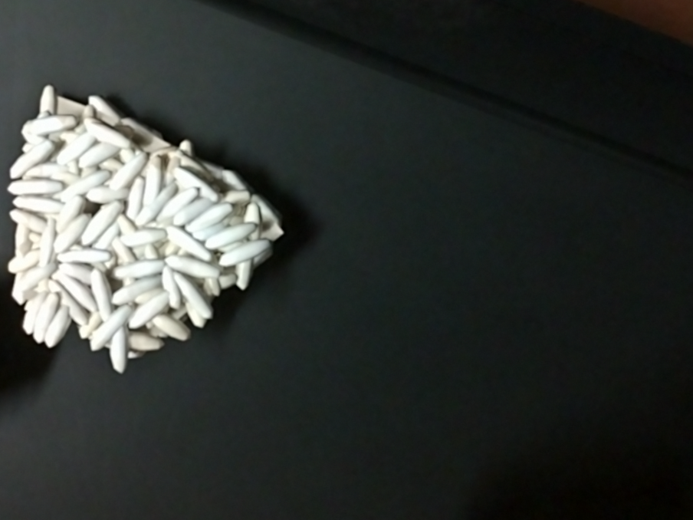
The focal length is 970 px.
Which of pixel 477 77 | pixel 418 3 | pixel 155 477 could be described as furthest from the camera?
pixel 155 477

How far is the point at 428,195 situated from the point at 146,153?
35 millimetres

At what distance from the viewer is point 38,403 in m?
0.13

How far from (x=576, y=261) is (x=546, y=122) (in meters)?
0.02

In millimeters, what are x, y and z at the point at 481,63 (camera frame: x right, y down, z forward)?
(14, -21, 102)

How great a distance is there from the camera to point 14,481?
132 mm

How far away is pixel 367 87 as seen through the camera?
120mm

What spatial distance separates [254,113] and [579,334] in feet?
0.16

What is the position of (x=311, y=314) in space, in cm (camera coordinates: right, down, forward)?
(-0.4, 0.7, 12.5)

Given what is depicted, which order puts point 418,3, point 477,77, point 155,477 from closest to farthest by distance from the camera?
point 418,3, point 477,77, point 155,477

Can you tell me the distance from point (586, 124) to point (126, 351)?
0.06 meters

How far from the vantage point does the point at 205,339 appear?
0.415ft

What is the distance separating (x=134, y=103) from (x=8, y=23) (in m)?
0.02

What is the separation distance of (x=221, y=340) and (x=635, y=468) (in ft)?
0.19

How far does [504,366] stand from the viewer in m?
0.12

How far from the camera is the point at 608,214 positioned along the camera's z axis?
0.397ft

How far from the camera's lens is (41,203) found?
0.11 m

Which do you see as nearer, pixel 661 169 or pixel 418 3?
pixel 418 3

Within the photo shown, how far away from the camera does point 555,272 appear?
123 mm

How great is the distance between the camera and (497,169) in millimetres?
121

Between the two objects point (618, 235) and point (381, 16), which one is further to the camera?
point (618, 235)

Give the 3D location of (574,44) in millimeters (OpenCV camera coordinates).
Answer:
(19, -18, 80)
